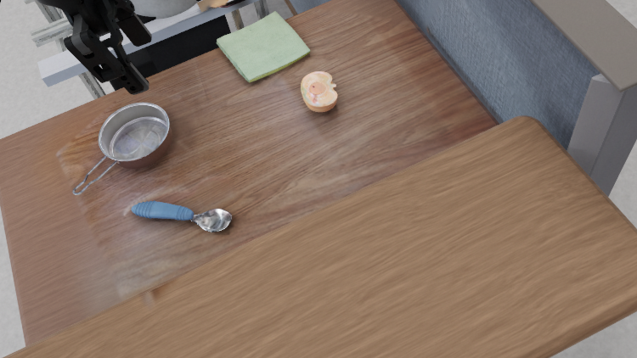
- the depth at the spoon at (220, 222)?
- 777 mm
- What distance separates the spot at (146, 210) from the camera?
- 784 mm
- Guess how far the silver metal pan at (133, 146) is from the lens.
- 866 mm
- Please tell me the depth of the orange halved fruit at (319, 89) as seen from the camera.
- 836 mm
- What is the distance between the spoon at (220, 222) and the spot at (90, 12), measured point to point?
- 305 mm
